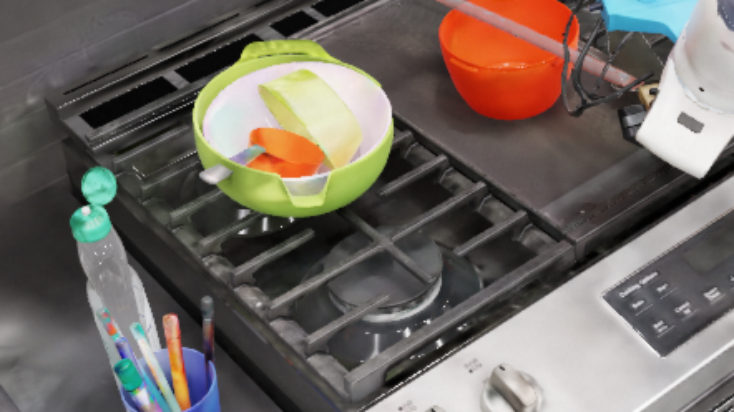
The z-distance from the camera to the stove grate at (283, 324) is 1.2m.
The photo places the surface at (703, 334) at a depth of 1.2m.
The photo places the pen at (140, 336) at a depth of 1.2m.
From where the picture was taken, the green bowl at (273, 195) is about 1.3m away.
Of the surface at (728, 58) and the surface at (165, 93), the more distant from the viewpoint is the surface at (165, 93).
